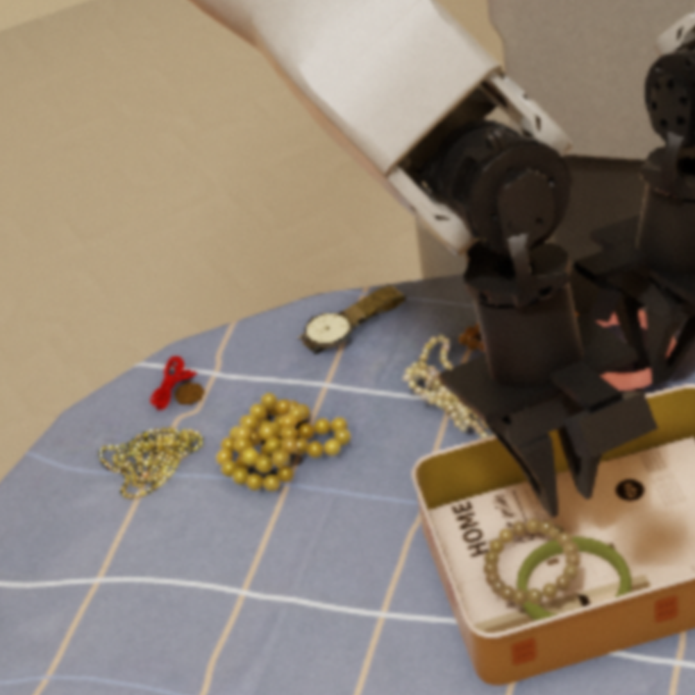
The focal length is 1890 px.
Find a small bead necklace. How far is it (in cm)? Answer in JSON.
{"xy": [141, 448], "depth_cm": 128.8}
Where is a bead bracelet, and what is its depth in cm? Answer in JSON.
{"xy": [493, 546], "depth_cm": 118.6}
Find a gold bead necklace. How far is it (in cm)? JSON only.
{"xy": [264, 462], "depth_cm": 125.2}
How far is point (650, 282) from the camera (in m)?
1.248
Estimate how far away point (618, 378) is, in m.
1.296
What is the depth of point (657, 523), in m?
1.204
